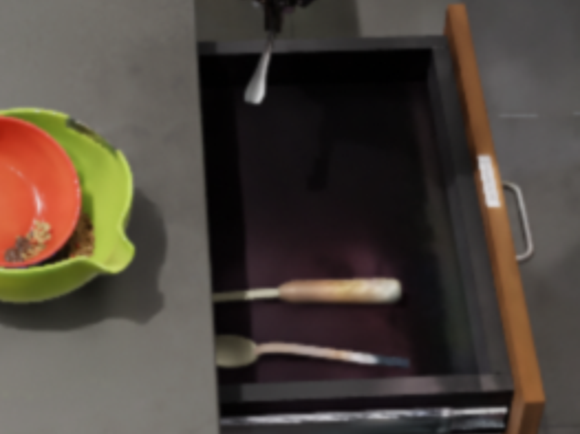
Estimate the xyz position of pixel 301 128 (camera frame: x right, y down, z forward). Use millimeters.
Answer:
(12, -93, 1969)

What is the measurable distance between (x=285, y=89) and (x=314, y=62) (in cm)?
4.5

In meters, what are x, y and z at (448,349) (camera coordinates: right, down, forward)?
(0.151, 0.125, 1.794)

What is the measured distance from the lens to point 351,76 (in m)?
2.006

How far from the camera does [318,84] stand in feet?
6.600

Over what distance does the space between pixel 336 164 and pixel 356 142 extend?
0.038 meters

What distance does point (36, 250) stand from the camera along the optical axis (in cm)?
166.8

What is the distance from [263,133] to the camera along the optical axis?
196.3cm

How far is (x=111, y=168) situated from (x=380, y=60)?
0.420 m

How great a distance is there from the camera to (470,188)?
6.096 feet

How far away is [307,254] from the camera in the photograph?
186.1 cm

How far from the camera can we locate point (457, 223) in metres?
1.864

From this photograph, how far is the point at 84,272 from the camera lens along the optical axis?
159.4 cm

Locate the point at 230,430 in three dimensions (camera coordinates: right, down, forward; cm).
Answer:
(-5.4, 19.2, 170.2)

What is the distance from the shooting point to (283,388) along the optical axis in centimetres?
169.6
